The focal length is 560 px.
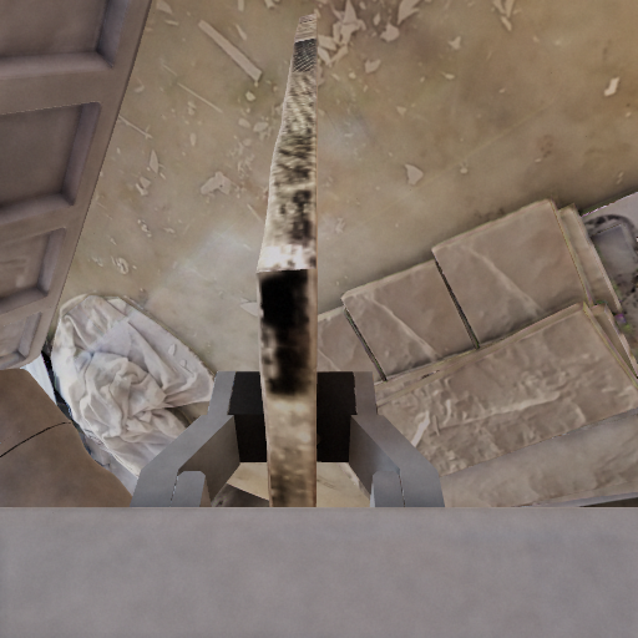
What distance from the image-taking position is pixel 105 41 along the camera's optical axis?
1.154ft

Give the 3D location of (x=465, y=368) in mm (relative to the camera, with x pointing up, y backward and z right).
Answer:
(-43, -493, 129)

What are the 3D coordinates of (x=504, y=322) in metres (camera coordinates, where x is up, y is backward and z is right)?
(-0.003, -0.485, 0.161)

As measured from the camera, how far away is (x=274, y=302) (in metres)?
0.102

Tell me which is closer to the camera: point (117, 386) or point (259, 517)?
point (259, 517)

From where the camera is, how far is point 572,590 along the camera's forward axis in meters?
0.088

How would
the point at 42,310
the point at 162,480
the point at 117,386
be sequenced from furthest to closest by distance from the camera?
the point at 117,386 > the point at 42,310 > the point at 162,480

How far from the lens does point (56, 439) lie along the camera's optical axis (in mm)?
327

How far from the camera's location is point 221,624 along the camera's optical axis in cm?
8.4

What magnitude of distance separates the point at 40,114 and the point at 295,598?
1.243 ft

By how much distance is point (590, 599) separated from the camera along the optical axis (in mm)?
87

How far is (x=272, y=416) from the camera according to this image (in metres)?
0.120

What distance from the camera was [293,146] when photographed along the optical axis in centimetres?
15.0

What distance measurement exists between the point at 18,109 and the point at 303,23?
0.582 ft

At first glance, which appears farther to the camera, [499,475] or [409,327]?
[499,475]

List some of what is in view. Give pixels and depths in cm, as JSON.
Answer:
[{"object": "white rag", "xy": [100, 378], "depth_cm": 70.3}, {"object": "rectangular tile", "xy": [537, 365], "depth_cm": 46.6}]

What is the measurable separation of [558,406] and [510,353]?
6.4cm

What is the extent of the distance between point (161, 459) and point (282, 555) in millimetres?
39
